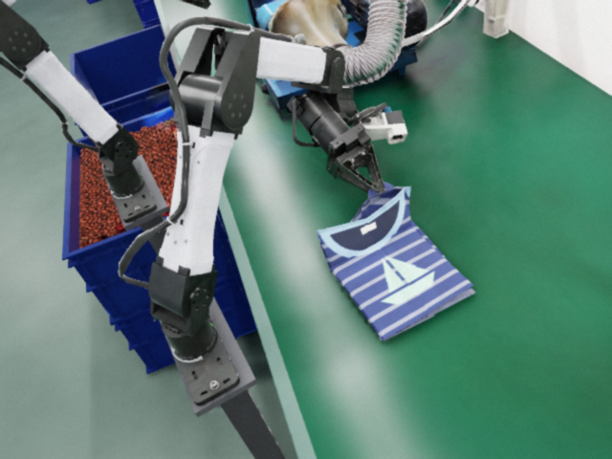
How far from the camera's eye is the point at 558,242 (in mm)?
830

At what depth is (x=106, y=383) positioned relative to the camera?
173.9cm

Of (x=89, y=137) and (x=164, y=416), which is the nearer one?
(x=89, y=137)

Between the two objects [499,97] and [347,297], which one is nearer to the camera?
[347,297]

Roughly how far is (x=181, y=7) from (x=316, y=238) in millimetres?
1281

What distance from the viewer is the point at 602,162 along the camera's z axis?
93.3 centimetres

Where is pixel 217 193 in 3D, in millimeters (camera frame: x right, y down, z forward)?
(-120, -48, 726)

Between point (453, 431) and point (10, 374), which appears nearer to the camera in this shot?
point (453, 431)

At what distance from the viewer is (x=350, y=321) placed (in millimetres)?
803

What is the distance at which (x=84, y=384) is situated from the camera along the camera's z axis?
175.3cm

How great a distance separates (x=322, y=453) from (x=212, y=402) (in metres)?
0.174

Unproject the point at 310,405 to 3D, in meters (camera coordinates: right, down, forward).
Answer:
(0.006, 0.237, 0.721)

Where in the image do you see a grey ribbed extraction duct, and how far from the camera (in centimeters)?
(385, 53), 99.5 centimeters

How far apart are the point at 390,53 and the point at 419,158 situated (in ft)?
0.668

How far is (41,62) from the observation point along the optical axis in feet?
2.911

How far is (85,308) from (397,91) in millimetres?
1423

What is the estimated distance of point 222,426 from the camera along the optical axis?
1.554 m

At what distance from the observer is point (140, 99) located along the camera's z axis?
1928 millimetres
